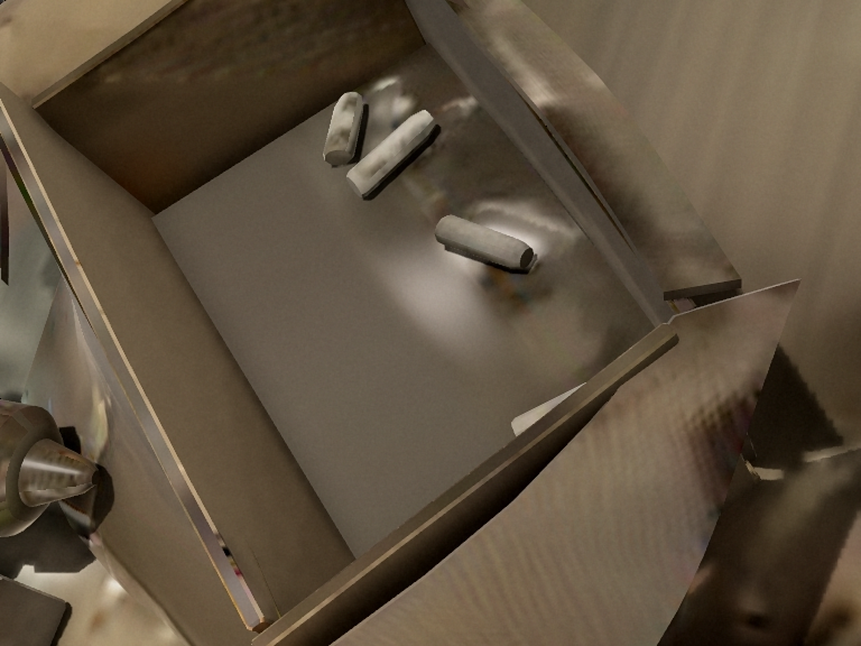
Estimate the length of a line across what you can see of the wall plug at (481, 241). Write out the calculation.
Real size ≈ 2.2 cm
Edges: (436, 225), (531, 260)
Apparent size = √((531 - 436)² + (260 - 225)²) = 101 px
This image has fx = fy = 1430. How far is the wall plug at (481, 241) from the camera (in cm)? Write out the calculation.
Depth = focal length × real size / apparent size = 1430 × 2.2 / 101 = 31.1 cm
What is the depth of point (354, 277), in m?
0.310
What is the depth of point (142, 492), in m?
0.292
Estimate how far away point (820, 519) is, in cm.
27.1
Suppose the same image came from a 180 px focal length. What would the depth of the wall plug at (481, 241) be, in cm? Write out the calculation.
Depth = focal length × real size / apparent size = 180 × 2.2 / 101 = 3.9 cm
